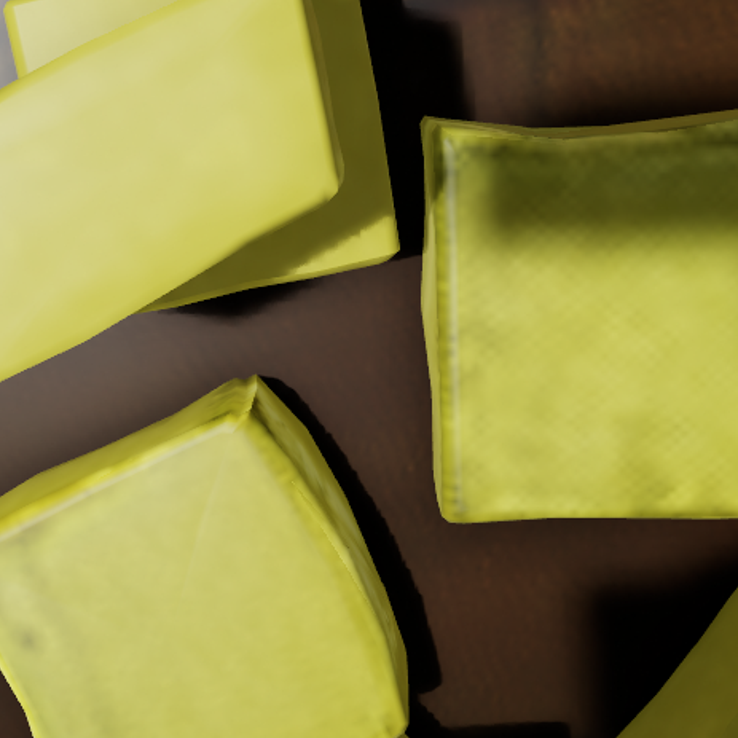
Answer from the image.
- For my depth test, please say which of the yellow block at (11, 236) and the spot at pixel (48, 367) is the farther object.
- The spot at pixel (48, 367).
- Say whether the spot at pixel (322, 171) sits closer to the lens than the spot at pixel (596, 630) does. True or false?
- True.
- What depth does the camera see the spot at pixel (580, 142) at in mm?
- ~147mm.
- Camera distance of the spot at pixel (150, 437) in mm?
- ~159mm.
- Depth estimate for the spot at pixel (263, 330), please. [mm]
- ~167mm.
